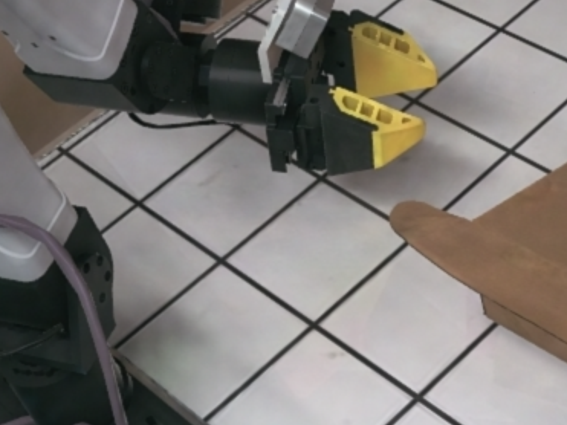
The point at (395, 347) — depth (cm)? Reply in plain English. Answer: Roughly 91.3 cm from the viewpoint.
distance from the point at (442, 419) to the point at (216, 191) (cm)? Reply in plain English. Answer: approx 28.6 cm
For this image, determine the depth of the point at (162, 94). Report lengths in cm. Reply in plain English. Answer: Depth: 88.3 cm.
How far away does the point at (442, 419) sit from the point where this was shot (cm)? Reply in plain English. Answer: I'd say 86.4 cm.
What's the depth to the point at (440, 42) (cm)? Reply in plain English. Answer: The depth is 111.8 cm.
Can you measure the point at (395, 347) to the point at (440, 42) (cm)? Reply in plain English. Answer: Just about 30.9 cm.
